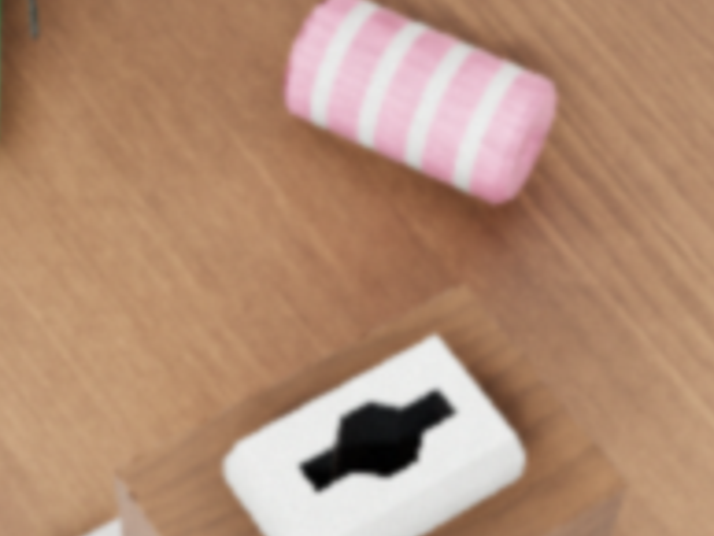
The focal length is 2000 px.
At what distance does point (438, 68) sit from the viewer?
439mm

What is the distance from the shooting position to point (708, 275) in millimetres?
449

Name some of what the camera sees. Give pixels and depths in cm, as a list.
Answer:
- roll (456, 112): 43.6 cm

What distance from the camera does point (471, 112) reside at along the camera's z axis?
1.428 feet

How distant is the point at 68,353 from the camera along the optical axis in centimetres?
43.0

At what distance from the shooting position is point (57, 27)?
18.90 inches

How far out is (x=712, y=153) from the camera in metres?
0.468

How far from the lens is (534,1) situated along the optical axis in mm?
493

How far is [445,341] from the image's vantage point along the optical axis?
316 millimetres
